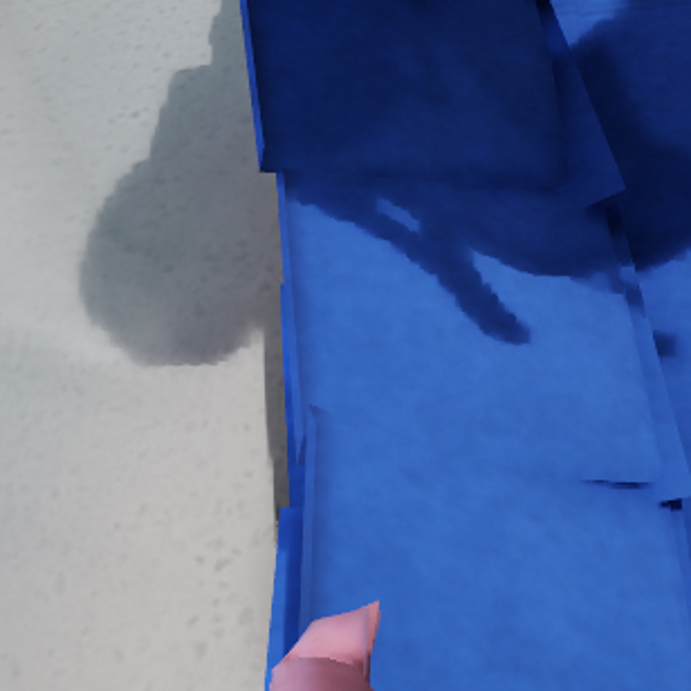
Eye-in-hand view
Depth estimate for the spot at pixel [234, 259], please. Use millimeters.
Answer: About 327 millimeters.
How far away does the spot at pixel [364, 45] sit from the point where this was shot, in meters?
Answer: About 0.280 meters.
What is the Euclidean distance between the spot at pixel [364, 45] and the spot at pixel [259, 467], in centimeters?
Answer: About 10.9 centimeters.
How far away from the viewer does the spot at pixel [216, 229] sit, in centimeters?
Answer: About 33.5 centimeters.
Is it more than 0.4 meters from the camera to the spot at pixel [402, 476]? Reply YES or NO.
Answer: NO.
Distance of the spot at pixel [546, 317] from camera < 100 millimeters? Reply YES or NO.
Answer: NO.
